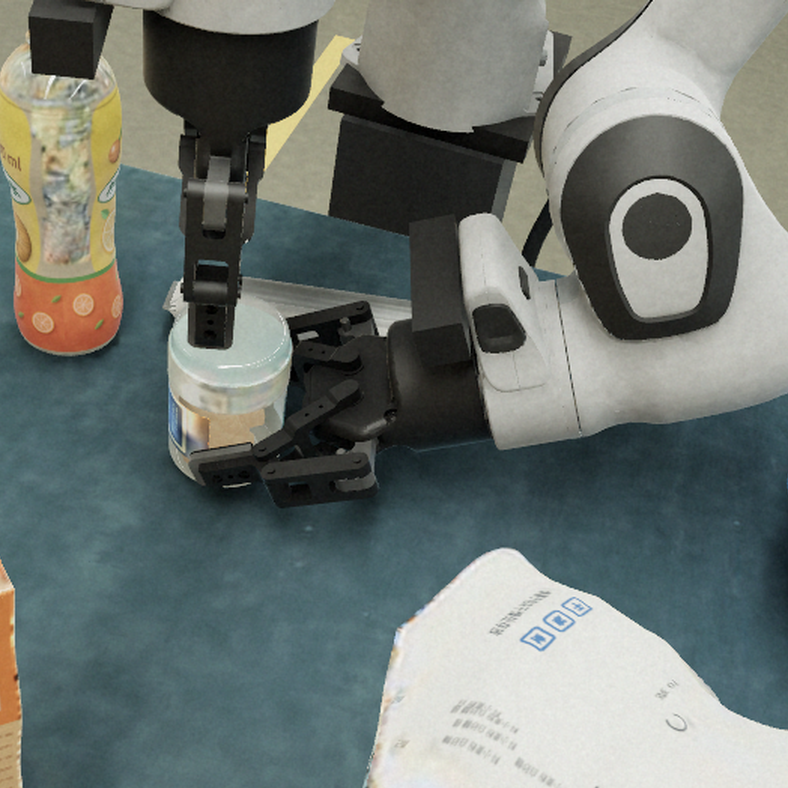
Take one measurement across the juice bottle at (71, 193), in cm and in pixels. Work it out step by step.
Actual size ≈ 5.8 cm
Edges: (12, 194), (115, 193)
Apparent size = √((115 - 12)² + (194 - 193)²) = 103 px
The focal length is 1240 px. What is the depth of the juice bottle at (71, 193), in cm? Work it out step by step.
Depth = focal length · actual size / apparent size = 1240 · 5.8 / 103 = 69.8 cm
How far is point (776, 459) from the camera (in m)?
0.804
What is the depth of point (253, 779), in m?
0.596
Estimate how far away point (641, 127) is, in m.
0.583
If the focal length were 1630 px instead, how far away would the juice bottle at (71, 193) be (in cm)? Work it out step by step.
Depth = focal length · actual size / apparent size = 1630 · 5.8 / 103 = 91.8 cm
